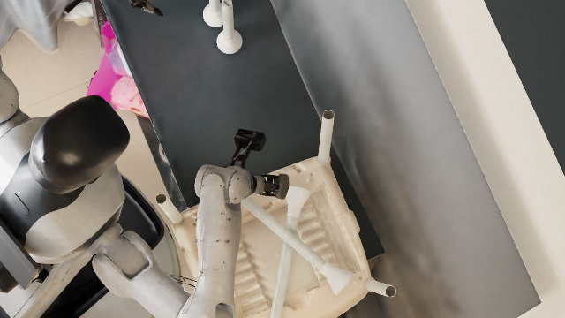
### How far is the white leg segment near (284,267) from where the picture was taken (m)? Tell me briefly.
Somewhere near 4.27 m.

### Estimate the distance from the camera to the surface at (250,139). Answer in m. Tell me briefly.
Somewhere near 4.08 m.

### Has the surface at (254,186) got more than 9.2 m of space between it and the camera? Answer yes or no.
no

